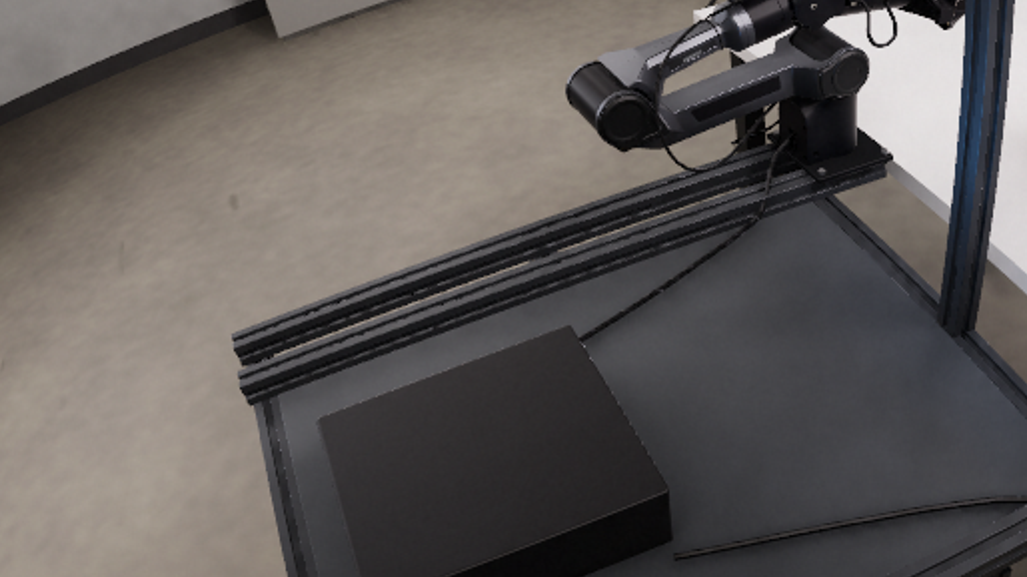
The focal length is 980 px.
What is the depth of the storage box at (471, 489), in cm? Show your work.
Real size ≈ 25.9 cm
Edges: (346, 536), (633, 429)
Size in the image = √((633 − 346)² + (536 − 429)²) = 306 px
Distance = focal length × real size / size in the image = 980 × 25.9 / 306 = 82.9 cm
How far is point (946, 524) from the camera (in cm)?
75.4
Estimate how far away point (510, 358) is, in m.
0.915
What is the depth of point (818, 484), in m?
0.817
